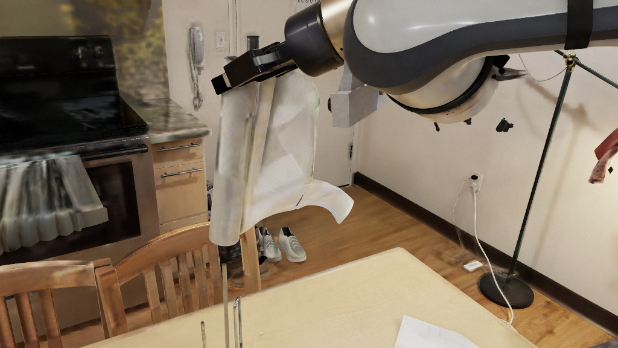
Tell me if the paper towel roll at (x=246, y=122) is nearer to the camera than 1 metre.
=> Yes.
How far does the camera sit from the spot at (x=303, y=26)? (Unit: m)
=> Roughly 0.472 metres.
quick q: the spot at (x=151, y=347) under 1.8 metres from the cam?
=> Yes.
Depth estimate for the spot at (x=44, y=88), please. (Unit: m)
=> Roughly 2.068 metres.
